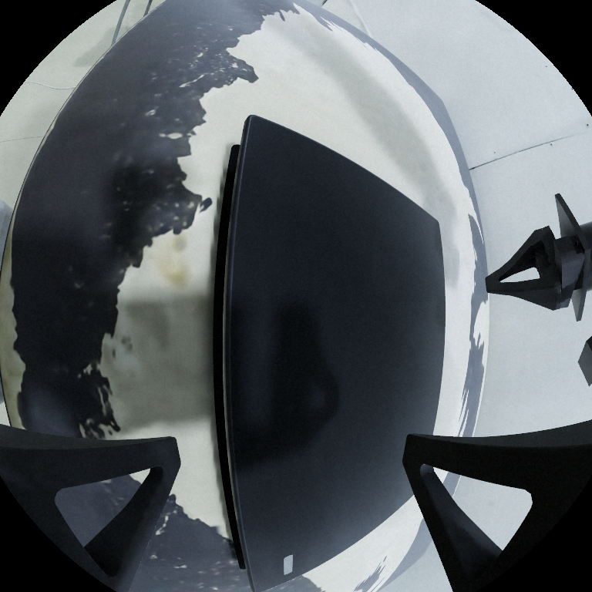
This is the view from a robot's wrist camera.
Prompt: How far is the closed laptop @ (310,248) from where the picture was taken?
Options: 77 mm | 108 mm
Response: 108 mm

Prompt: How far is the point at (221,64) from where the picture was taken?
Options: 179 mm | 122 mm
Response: 122 mm

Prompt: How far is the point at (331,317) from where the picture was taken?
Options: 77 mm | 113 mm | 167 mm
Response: 113 mm

